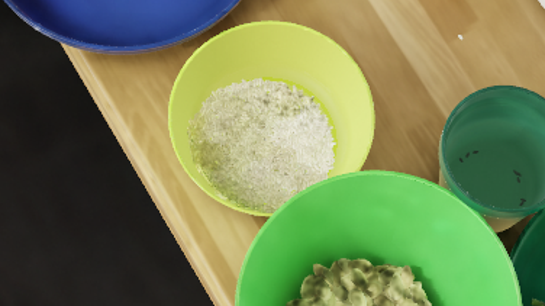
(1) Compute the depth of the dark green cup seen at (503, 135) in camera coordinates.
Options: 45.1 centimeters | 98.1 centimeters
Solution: 98.1 centimeters
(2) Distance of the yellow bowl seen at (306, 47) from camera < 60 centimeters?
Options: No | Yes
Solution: No
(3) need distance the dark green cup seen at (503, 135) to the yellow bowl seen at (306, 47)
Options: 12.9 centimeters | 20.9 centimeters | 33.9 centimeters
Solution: 12.9 centimeters
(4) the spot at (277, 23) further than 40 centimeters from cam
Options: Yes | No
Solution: Yes
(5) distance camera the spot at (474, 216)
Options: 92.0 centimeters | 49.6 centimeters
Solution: 92.0 centimeters
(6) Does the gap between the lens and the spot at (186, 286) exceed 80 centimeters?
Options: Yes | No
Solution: Yes
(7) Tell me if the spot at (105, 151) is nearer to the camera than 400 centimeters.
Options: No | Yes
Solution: Yes
